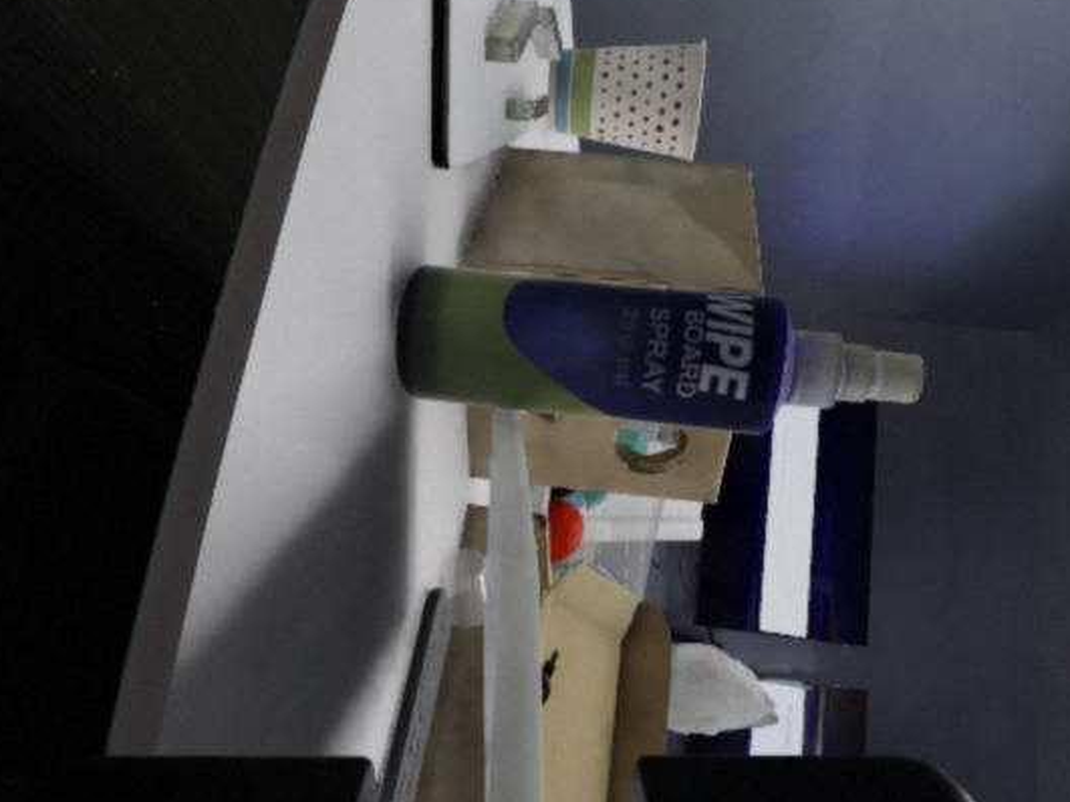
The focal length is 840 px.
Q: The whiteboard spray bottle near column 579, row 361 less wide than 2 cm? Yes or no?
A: no
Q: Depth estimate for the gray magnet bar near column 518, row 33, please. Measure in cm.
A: 36.9 cm
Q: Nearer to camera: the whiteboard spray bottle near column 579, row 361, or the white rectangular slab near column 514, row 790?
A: the white rectangular slab
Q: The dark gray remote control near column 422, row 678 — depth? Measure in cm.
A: 37.1 cm
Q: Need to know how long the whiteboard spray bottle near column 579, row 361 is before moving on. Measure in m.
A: 0.139 m
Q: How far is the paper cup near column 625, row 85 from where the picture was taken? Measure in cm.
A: 62.1 cm
